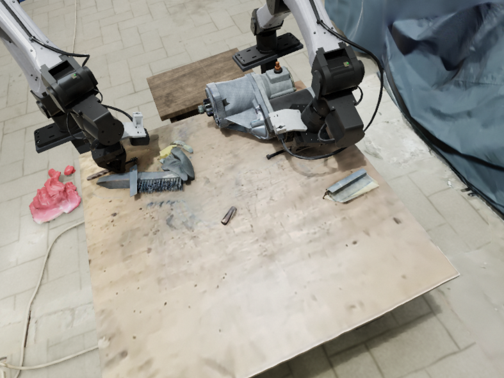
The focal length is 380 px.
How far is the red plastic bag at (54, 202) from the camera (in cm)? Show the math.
True size ≈ 19.7 cm
Edge pixels: (42, 224), (67, 182)
Size in the image = √((67 - 42)² + (224 - 182)²) = 49 px
Distance = focal length × true size / size in the image = 380 × 19.7 / 49 = 152.8 cm
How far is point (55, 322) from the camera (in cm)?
119.0
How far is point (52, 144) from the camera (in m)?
1.020
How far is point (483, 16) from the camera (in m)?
1.117
